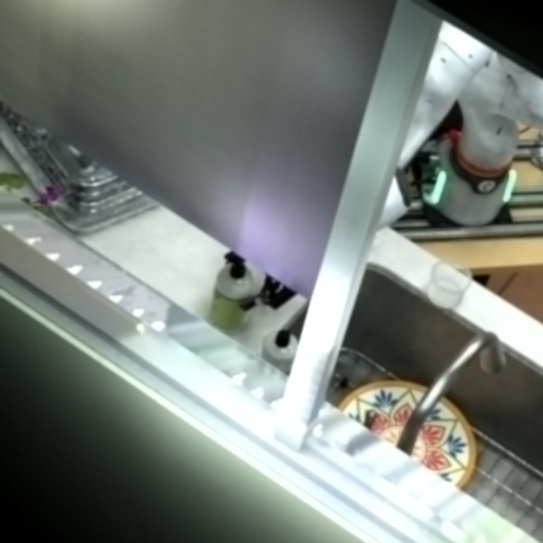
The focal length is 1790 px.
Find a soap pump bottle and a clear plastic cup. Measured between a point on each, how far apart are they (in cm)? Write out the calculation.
Soap pump bottle: at (226, 285), depth ≈ 303.2 cm
Clear plastic cup: at (446, 278), depth ≈ 327.8 cm
Gap across the image ≈ 38.8 cm
Depth gap = 327.8 − 303.2 = 24.6 cm
Total distance = √(gap across the image² + depth gap²) = √(38.8² + 24.6²) = 45.9 cm
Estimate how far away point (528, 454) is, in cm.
337.3
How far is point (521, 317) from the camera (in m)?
3.27
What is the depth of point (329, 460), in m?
2.56
